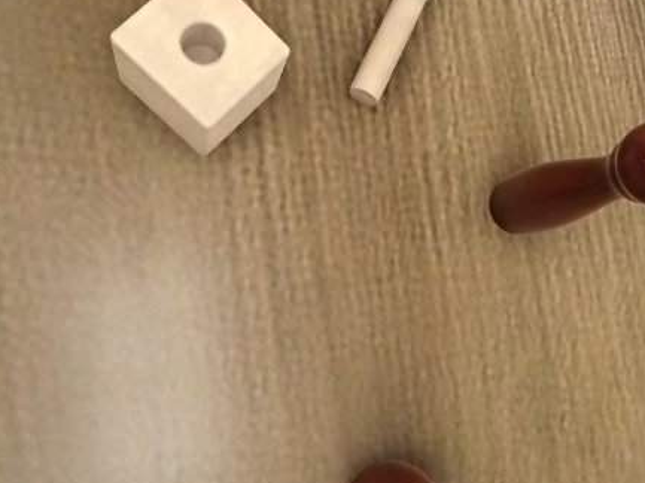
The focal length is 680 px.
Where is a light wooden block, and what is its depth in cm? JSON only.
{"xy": [216, 87], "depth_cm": 15.5}
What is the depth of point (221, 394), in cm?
17.3
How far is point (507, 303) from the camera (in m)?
0.199
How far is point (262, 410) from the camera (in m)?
0.176
